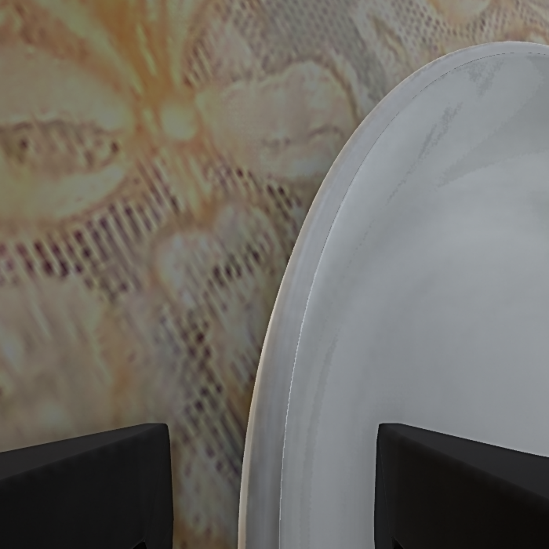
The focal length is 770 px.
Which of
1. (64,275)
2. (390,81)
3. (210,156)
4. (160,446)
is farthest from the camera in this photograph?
(390,81)

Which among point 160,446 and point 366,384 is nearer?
point 160,446

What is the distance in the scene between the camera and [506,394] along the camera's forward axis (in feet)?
0.476

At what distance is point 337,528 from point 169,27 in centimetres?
8.4

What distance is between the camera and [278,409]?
0.260ft

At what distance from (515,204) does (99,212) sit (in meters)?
0.089

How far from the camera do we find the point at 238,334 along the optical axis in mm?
120

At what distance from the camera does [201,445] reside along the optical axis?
0.364 ft

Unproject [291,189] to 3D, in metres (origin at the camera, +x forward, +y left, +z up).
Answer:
(0.136, -0.003, 0.015)

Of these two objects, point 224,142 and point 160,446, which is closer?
point 160,446

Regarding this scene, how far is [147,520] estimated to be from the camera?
0.234 feet

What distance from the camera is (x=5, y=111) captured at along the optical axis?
10.7cm

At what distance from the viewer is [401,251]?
5.27 inches

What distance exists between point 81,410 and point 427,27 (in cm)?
12.2

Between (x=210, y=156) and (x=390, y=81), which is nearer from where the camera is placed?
(x=210, y=156)

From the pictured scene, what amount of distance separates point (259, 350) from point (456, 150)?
0.052 meters

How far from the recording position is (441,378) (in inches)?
5.28

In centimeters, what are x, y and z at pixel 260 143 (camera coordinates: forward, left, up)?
(13.5, 0.2, 2.3)

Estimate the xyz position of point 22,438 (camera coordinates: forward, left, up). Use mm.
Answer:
(96, 31, -20)

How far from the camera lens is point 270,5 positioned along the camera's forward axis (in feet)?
0.480

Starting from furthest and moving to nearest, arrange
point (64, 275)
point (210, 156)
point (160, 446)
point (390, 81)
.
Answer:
point (390, 81) → point (210, 156) → point (64, 275) → point (160, 446)

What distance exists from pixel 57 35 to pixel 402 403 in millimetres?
78

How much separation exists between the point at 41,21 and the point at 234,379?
59 mm
